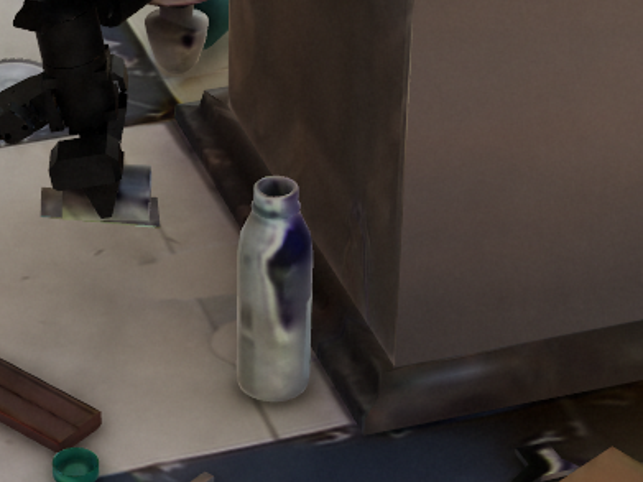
What would you say the width of the bottle located at (270,366) is?
Answer: 0.06 metres.
how far is the spanner located at (541,461) from the bottle located at (270,366) in real life
Answer: 0.24 metres.
The bottle located at (270,366) — depth?
Answer: 2.02 metres.
